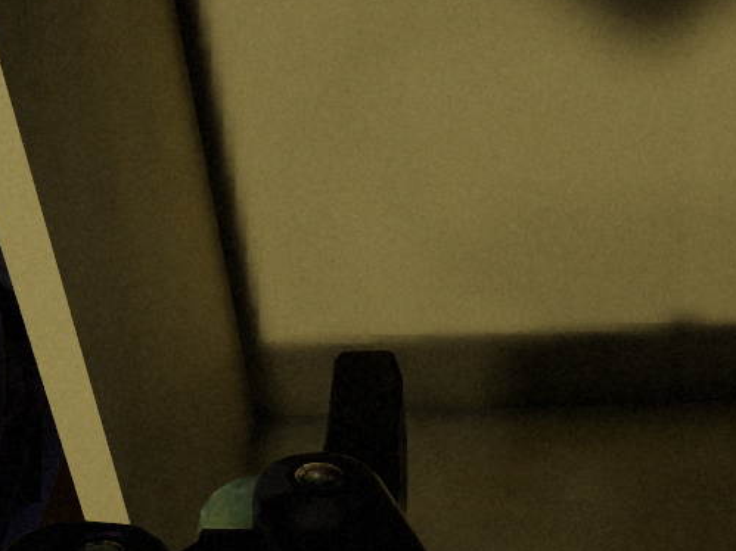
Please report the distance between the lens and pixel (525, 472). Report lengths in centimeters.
53.4 cm

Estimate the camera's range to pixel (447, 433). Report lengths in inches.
21.9 in

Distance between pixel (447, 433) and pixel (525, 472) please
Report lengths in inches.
1.6 in

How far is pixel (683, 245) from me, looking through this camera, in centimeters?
51.7 cm

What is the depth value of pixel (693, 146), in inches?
19.4 in

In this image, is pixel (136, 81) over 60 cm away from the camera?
no

